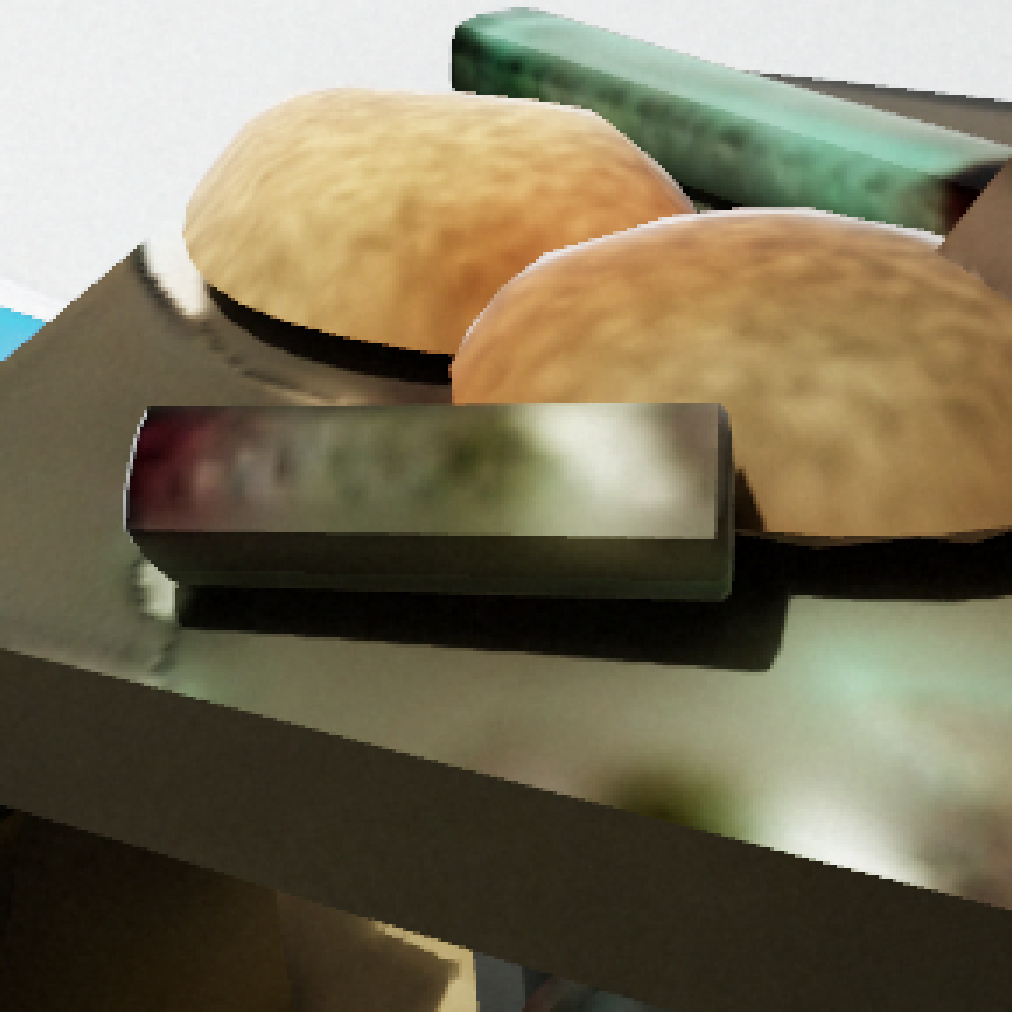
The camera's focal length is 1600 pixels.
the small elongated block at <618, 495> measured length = 5.4 centimetres
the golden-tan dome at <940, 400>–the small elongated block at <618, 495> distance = 3.3 centimetres
